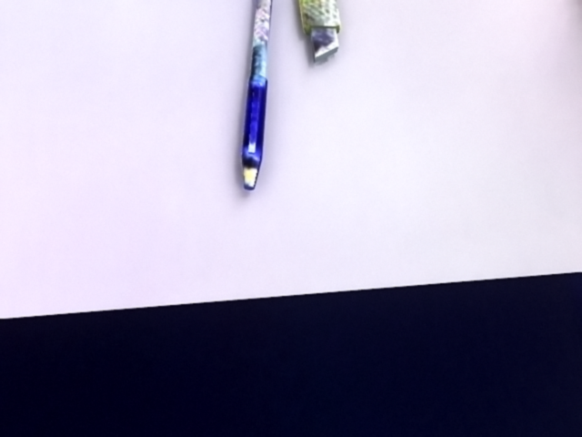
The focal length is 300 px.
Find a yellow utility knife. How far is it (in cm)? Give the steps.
Pixel: (318, 24)
Opposite edges: (304, 31), (340, 25)
Size in pixels = √((340 - 304)² + (31 - 25)²) = 36 px
Real size ≈ 1.9 cm
Depth = focal length × real size / size in pixels = 300 × 1.9 / 36 = 15.8 cm
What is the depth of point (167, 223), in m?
0.13
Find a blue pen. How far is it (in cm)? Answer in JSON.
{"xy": [265, 7], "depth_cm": 15.5}
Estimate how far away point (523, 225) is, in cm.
14.9
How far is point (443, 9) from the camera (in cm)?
18.2
